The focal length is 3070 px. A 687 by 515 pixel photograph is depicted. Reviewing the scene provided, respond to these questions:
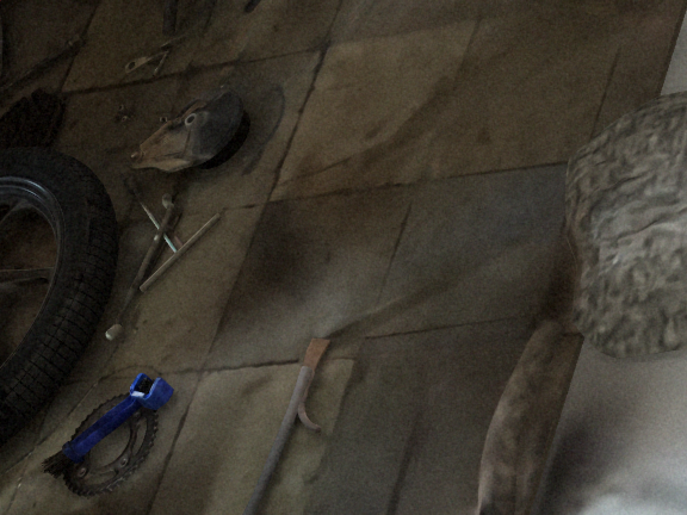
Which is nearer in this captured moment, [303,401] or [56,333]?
[303,401]

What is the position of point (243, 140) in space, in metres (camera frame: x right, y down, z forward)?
(-0.147, -0.174, 4.541)

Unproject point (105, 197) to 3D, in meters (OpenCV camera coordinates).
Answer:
(-0.356, -0.090, 4.592)

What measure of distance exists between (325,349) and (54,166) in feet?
2.314

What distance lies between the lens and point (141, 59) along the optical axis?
4829 mm

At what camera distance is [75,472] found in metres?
4.322

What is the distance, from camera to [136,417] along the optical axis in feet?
14.144

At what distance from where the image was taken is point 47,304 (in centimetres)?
447.1

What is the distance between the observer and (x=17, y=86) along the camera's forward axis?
5001 millimetres

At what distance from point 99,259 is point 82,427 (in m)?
0.268

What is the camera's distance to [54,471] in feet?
14.185

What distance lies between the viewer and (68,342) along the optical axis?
443.2 cm

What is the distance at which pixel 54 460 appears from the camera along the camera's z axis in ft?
14.170

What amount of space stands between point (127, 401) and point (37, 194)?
491 mm

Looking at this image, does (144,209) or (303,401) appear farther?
(144,209)

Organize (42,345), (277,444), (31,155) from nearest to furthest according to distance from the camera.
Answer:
(277,444) → (42,345) → (31,155)

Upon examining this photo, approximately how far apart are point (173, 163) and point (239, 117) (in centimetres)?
11.9
